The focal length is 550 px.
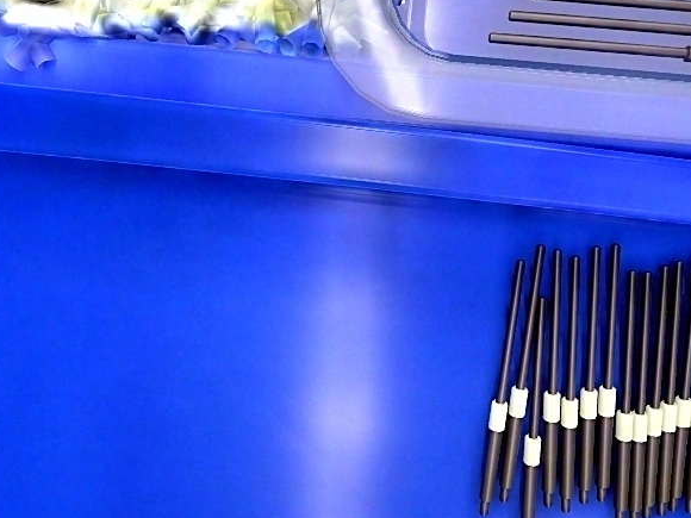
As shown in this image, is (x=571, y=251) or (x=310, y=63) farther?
(x=571, y=251)

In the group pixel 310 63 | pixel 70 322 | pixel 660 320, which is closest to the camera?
pixel 310 63

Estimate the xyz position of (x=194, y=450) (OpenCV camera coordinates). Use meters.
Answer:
(-0.050, 0.065, 0.199)

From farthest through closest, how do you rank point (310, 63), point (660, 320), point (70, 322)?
point (70, 322)
point (660, 320)
point (310, 63)

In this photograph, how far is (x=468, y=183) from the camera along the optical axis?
5.38 inches

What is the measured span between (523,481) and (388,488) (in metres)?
0.047

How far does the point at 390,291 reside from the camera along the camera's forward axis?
0.182 metres

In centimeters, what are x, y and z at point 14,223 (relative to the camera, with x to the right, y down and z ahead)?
(-10.1, -1.2, 18.4)

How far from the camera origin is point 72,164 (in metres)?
0.179

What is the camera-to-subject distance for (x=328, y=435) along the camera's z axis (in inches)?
7.68

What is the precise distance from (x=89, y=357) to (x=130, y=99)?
0.095 m

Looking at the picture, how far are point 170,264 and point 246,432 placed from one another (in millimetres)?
63

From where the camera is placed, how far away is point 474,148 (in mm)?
135

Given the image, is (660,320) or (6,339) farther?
(6,339)

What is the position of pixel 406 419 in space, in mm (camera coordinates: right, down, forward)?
(22, 55, 192)

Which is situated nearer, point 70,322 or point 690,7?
point 690,7

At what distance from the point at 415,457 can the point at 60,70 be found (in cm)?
15.8

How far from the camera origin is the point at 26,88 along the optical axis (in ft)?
0.457

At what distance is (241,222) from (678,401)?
0.155 metres

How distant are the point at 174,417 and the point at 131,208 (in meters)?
0.071

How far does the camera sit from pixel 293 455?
19.8 cm

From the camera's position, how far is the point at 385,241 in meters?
0.179

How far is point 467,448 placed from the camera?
19.2 cm
